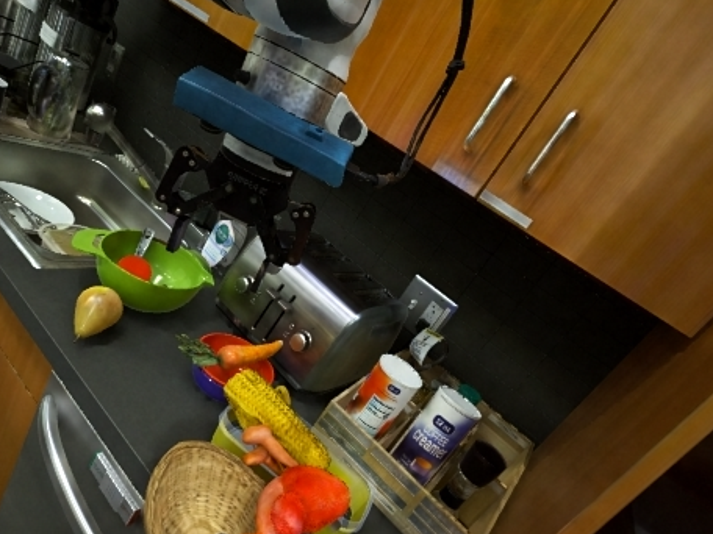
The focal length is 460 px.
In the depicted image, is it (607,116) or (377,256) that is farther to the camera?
(377,256)

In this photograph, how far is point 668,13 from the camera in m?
0.567

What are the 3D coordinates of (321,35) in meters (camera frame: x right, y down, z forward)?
(-0.026, -0.163, 0.336)

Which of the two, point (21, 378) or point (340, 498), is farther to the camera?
point (21, 378)

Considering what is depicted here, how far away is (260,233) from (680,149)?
19.06 inches

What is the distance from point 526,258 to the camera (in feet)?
3.044

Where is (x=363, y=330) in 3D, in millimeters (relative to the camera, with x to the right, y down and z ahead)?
(9, 113, 818)

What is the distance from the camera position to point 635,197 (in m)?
0.582

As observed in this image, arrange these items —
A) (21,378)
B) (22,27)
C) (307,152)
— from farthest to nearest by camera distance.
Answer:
(22,27) → (21,378) → (307,152)

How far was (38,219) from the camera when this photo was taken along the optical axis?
1055 millimetres

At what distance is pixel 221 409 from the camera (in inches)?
28.07

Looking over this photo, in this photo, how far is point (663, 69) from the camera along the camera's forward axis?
0.569 metres

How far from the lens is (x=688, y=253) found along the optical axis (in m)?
0.559

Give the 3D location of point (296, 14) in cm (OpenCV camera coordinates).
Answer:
(-4.0, -16.0, 30.2)

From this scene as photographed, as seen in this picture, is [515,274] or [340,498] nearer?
[340,498]

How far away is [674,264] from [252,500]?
574 mm

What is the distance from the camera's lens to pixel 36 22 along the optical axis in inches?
51.09

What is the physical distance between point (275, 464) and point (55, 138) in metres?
1.139

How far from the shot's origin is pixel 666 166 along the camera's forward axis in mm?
568

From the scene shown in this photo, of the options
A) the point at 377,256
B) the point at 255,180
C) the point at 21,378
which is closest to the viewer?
the point at 255,180

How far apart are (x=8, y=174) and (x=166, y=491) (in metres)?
1.025

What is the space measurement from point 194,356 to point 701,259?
0.666 metres

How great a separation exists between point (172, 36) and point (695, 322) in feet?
4.695
